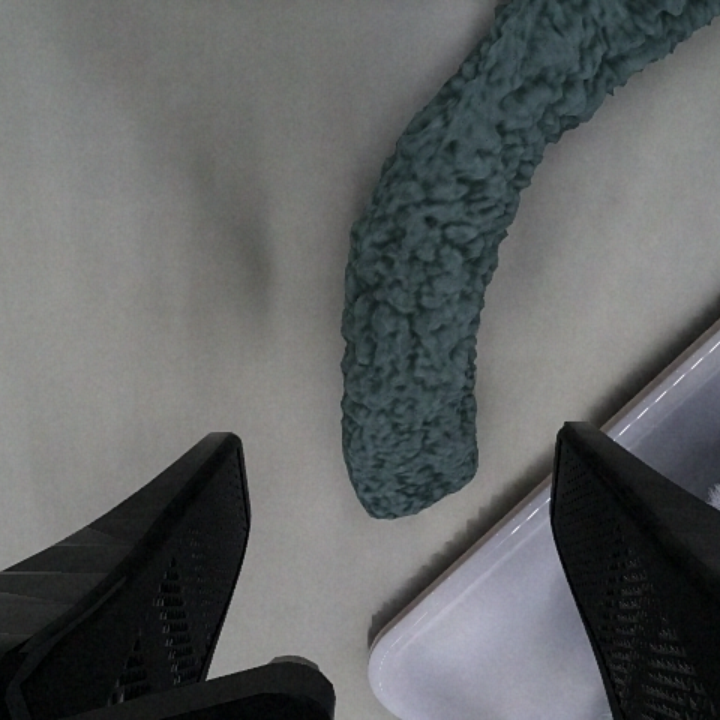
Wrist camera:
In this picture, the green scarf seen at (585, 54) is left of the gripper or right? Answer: right
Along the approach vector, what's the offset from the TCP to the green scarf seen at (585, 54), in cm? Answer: about 3.3 cm
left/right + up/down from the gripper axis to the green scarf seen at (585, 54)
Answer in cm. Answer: 3.6 cm right; 7.3 cm up
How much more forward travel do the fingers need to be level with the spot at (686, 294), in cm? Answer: about 5.2 cm
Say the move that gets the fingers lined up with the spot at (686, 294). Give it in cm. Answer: 7.4 cm right; 1.9 cm up
